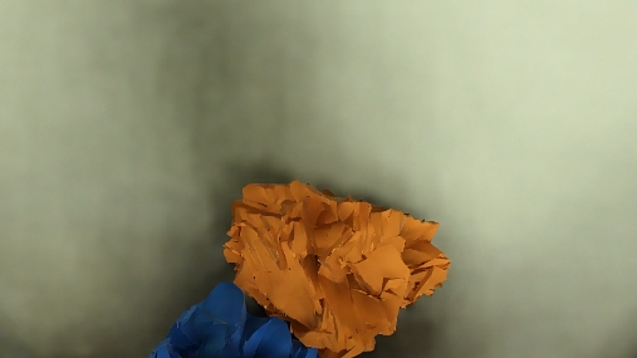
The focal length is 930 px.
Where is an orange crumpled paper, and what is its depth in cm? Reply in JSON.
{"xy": [321, 255], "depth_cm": 16.3}
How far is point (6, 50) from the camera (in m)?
0.20
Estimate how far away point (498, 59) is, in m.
0.18
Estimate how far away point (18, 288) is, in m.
0.20
